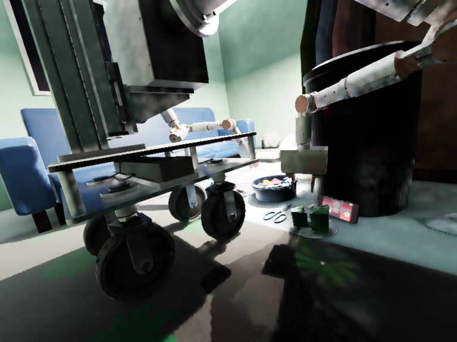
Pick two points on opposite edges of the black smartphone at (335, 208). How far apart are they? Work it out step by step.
Actual span ≈ 15.4 cm
Opposite edges: (318, 204), (359, 214)
Apparent span = sqrt((359 - 318)^2 + (214 - 204)^2) = 42 px
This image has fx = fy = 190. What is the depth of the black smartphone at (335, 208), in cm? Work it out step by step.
Distance = focal length * actual span / apparent span = 190 * 15.4 / 42 = 69.7 cm
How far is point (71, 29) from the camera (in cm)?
44.2
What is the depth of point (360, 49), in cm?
58.6
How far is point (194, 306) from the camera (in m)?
0.439
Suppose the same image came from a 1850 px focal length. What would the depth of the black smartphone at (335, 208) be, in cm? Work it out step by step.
Distance = focal length * actual span / apparent span = 1850 * 15.4 / 42 = 678.3 cm
